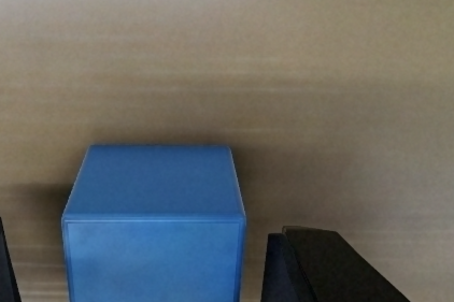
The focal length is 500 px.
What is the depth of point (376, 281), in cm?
7.8
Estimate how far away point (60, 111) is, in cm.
10.0
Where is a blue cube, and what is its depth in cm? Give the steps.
Pixel: (181, 228)
Edge pixels: (63, 246), (244, 251)
Apparent size = √((244 - 63)² + (251 - 246)²) = 181 px
Actual size ≈ 2.9 cm
Distance from the camera = focal length × actual size / apparent size = 500 × 2.9 / 181 = 8.0 cm
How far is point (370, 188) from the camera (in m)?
0.108
